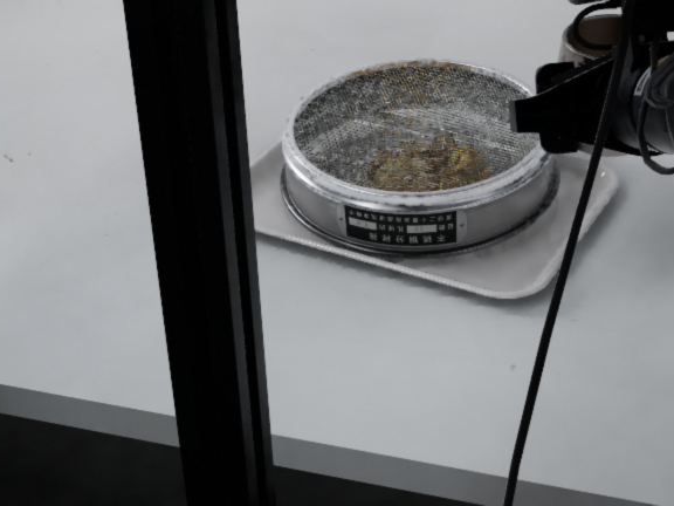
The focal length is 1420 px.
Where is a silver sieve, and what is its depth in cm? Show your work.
Pixel: (318, 206)
Endpoints: (284, 158), (556, 158)
Span in the image = 556 - 284 = 272 px
Actual span: about 19.3 cm
Depth = focal length * actual span / span in the image = 1420 * 19.3 / 272 = 100.8 cm
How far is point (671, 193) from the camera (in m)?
1.042
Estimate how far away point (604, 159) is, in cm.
108.6
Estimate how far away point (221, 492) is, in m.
0.613
